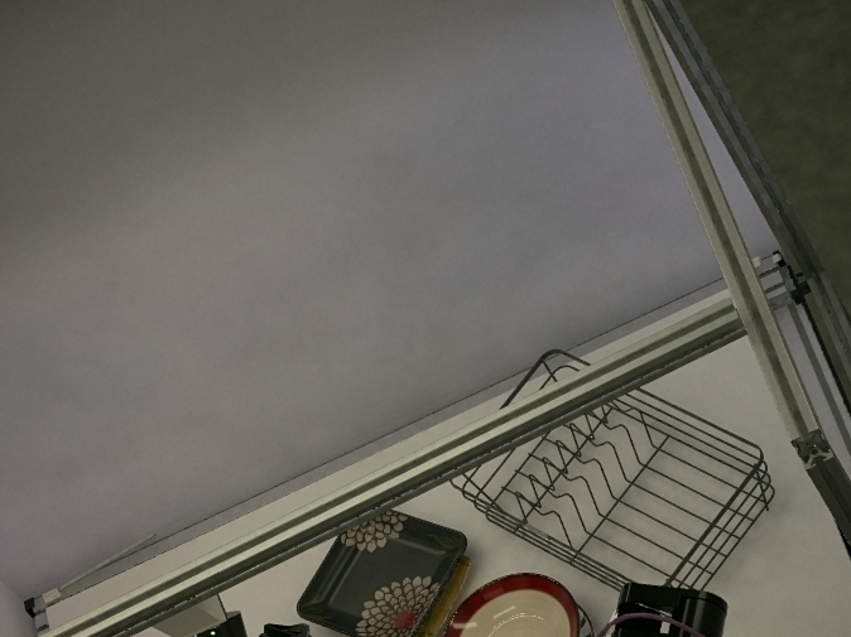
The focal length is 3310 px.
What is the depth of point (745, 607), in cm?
430.1
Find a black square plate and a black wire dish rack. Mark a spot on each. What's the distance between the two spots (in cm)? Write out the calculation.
Black square plate: pixel (392, 569), depth ≈ 452.2 cm
Black wire dish rack: pixel (763, 491), depth ≈ 433.1 cm
Offset across the image ≈ 50.5 cm
Depth offset = 452.2 - 433.1 = 19.1 cm
Distance = √(offset across the image² + depth offset²) = √(50.5² + 19.1²) = 54.0 cm
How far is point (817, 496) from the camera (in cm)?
435.6
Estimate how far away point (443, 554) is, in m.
4.506
